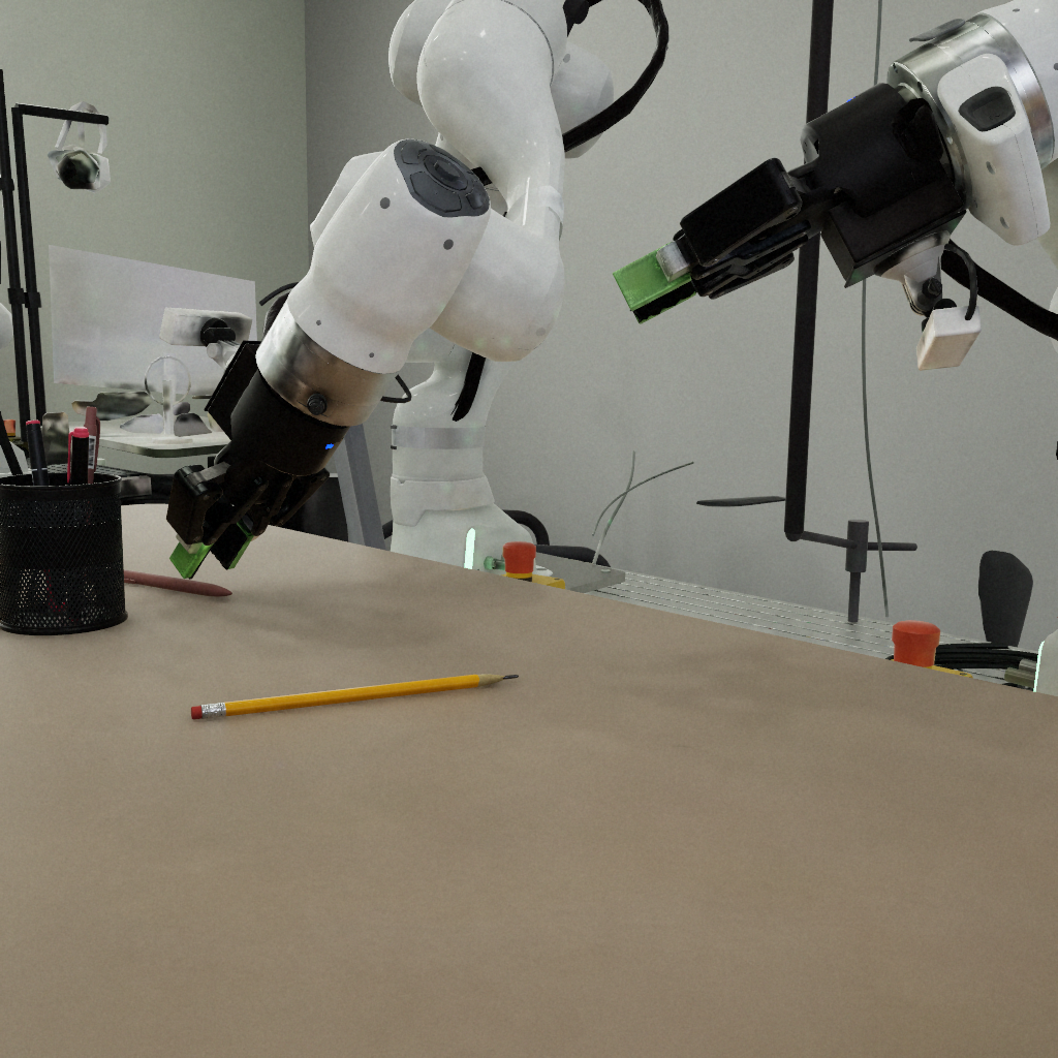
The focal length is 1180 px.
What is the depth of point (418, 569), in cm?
101.2
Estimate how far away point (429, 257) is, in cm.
72.6
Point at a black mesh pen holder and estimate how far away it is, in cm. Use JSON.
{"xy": [61, 554], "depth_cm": 76.8}
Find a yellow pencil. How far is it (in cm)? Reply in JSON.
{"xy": [309, 697], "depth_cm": 62.9}
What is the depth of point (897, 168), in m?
0.606
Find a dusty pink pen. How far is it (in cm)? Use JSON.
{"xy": [161, 581], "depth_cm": 91.8}
